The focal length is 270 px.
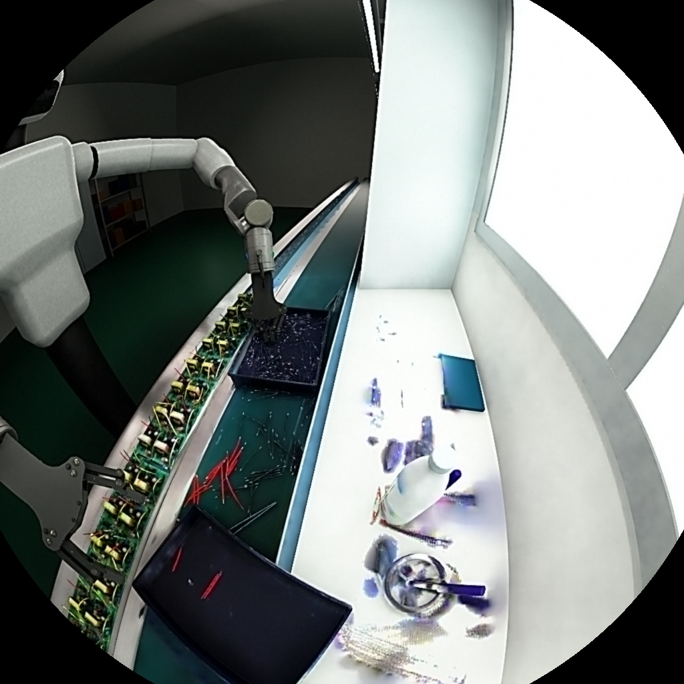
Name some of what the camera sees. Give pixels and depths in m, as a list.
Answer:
- green circuit board panel (193, 393): 0.452 m
- bottle (402, 504): 0.302 m
- black tray (280, 610): 0.184 m
- teal box (463, 372): 0.636 m

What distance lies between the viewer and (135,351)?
1.587 m

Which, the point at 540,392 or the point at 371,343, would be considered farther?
the point at 371,343

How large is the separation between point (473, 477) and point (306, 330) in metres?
0.472

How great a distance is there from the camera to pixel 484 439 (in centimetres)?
50.0

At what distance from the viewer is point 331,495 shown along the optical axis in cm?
40.8

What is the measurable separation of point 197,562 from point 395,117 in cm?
102.9

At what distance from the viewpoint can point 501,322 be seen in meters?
0.554

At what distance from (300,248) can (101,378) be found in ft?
3.424

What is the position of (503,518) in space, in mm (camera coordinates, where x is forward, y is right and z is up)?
(362, 301, -330)

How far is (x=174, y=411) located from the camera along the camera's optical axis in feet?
1.345

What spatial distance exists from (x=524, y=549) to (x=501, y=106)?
103.6 centimetres

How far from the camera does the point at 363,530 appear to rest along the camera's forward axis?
1.189ft

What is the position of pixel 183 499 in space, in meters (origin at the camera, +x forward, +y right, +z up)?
(0.308, -0.240, -0.238)

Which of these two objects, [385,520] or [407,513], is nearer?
[407,513]

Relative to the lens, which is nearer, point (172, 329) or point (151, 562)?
point (151, 562)

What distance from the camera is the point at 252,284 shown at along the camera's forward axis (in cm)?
50.5

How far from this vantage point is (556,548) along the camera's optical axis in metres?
0.210
